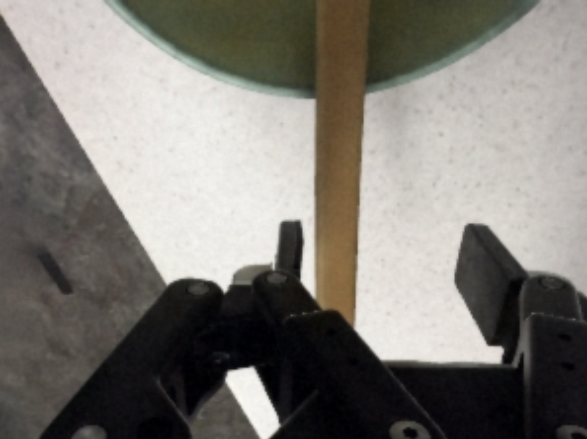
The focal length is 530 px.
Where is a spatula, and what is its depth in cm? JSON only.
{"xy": [340, 20], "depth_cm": 16.4}
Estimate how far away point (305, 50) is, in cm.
18.7
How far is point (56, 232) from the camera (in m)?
1.495
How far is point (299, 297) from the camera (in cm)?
12.0
